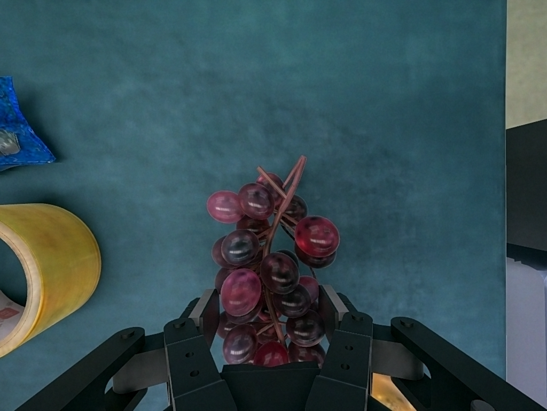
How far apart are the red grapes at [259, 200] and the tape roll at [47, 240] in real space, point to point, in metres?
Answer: 0.137 metres
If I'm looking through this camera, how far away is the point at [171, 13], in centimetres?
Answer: 18.4 centimetres
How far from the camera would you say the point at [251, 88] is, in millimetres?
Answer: 189 millimetres
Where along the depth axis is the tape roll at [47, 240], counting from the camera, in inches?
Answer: 6.0 inches
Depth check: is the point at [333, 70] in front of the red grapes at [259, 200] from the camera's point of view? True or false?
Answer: False
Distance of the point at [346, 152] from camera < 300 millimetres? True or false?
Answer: True
